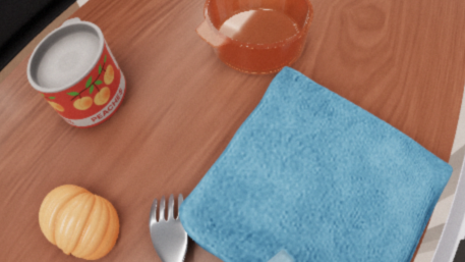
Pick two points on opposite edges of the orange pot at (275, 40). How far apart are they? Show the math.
Actual size ~ 8.5 cm
Edges: (204, 3), (306, 37)
Apparent size = sqrt((306 - 204)**2 + (37 - 3)**2) = 108 px
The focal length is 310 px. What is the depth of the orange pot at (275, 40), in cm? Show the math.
Distance = focal length * actual size / apparent size = 310 * 8.5 / 108 = 24.4 cm
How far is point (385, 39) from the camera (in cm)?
26.5
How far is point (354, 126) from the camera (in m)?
0.207
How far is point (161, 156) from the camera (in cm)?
21.8
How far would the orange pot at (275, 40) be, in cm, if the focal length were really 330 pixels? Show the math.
Distance = focal length * actual size / apparent size = 330 * 8.5 / 108 = 26.0 cm
